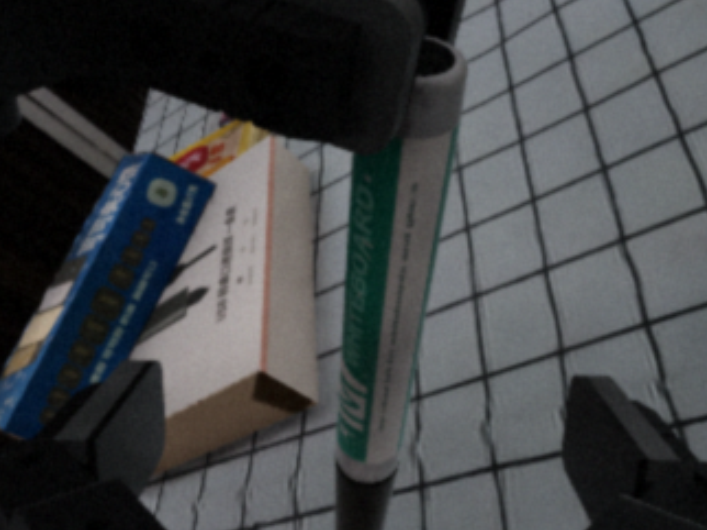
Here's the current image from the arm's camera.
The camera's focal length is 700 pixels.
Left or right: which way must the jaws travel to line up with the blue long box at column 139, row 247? left
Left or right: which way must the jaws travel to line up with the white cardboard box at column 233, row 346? left
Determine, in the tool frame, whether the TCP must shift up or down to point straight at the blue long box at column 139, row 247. down
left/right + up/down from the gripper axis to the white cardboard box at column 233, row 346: left by 7.4 centimetres, then down by 7.5 centimetres
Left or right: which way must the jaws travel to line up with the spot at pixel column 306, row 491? left
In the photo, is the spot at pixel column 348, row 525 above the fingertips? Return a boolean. false
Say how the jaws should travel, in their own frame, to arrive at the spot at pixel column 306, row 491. left by 3.1 centimetres, then down by 13.8 centimetres, then forward by 18.0 centimetres
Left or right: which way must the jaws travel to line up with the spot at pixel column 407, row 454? right
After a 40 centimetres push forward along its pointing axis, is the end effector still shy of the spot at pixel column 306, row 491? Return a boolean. false
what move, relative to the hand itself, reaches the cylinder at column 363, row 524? left by 0.0 centimetres, then down by 4.4 centimetres, then forward by 1.7 centimetres
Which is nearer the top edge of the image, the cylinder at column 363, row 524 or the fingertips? the fingertips
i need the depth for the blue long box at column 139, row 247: 47.0 centimetres
